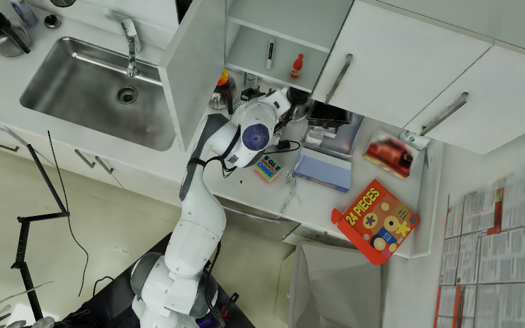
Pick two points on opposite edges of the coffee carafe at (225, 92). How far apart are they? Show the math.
Actual size ≈ 16.5 cm
Endpoints: (220, 109), (231, 76)
Apparent size = √((231 - 220)² + (109 - 76)²) = 35 px
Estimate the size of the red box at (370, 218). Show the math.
Actual size ≈ 26.7 cm
Endpoints: (352, 202), (399, 244)
Apparent size = √((399 - 352)² + (244 - 202)²) = 63 px
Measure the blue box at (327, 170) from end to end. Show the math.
Actual size ≈ 25.3 cm
Endpoints: (296, 160), (350, 178)
Apparent size = √((350 - 296)² + (178 - 160)²) = 57 px
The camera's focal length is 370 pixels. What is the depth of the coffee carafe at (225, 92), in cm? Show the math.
Distance from the camera = focal length · actual size / apparent size = 370 · 16.5 / 35 = 174.4 cm
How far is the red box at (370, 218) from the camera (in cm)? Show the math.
Distance from the camera = focal length · actual size / apparent size = 370 · 26.7 / 63 = 156.8 cm
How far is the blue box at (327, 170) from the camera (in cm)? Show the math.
Distance from the camera = focal length · actual size / apparent size = 370 · 25.3 / 57 = 164.2 cm
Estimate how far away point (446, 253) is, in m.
1.36
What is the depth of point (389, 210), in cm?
161.9
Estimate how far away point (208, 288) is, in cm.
86.6
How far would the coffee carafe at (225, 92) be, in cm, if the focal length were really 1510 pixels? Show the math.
Distance from the camera = focal length · actual size / apparent size = 1510 · 16.5 / 35 = 711.9 cm
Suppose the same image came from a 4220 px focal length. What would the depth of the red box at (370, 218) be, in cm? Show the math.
Distance from the camera = focal length · actual size / apparent size = 4220 · 26.7 / 63 = 1788.5 cm
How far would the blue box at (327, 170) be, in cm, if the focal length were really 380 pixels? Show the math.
Distance from the camera = focal length · actual size / apparent size = 380 · 25.3 / 57 = 168.7 cm
